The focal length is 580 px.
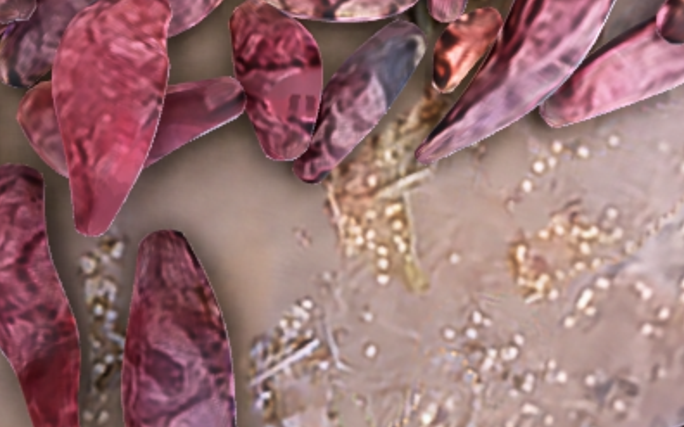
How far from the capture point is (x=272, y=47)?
203 millimetres

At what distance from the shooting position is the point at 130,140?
0.570 ft

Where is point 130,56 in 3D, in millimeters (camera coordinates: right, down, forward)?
(-68, -49, 181)

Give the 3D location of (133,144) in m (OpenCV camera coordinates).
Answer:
(-0.065, -0.021, 0.174)

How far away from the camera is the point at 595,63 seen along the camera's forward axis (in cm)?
22.4

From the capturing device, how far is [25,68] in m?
0.193

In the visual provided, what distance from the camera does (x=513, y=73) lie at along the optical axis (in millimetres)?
211

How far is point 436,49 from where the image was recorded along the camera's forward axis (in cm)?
22.1

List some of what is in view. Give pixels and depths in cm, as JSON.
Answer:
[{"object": "big purple chili", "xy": [197, 417], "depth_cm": 17.4}]

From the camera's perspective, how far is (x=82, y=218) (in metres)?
0.161

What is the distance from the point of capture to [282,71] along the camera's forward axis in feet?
0.654
